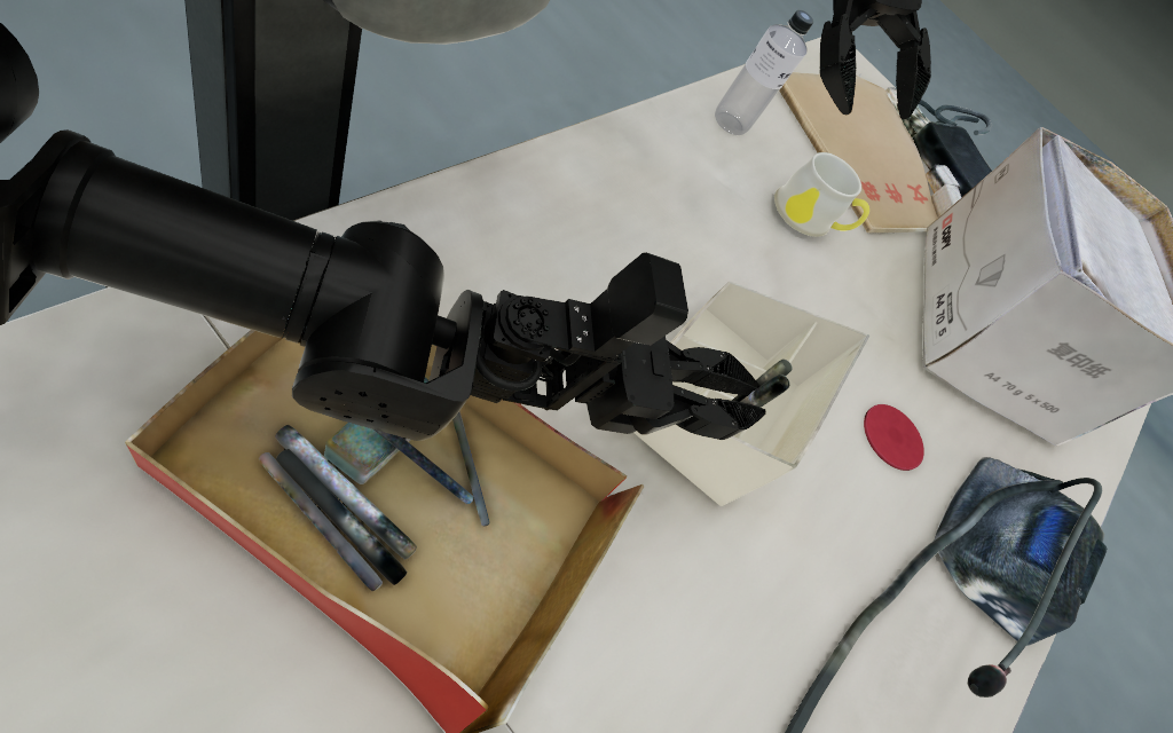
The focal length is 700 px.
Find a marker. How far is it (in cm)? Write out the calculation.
Location: (400, 541)
Edges: (280, 429), (413, 554)
Span in pixels = √((413 − 280)² + (554 − 429)²) = 183 px
Physical span ≈ 15.2 cm
Depth = focal length × physical span ÷ span in pixels = 700 × 15.2 ÷ 183 = 58.1 cm
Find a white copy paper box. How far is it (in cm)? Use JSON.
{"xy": [1086, 304], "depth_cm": 82.0}
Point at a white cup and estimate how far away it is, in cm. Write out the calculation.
Location: (811, 199)
Edges: (794, 229), (855, 172)
Span in pixels = √((855 − 794)² + (229 − 172)²) = 83 px
Physical span ≈ 11.7 cm
Depth = focal length × physical span ÷ span in pixels = 700 × 11.7 ÷ 83 = 98.7 cm
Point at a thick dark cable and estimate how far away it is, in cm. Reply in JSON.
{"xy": [796, 722], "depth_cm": 63.7}
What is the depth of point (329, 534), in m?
0.56
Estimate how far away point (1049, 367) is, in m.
0.90
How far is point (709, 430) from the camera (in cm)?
59.1
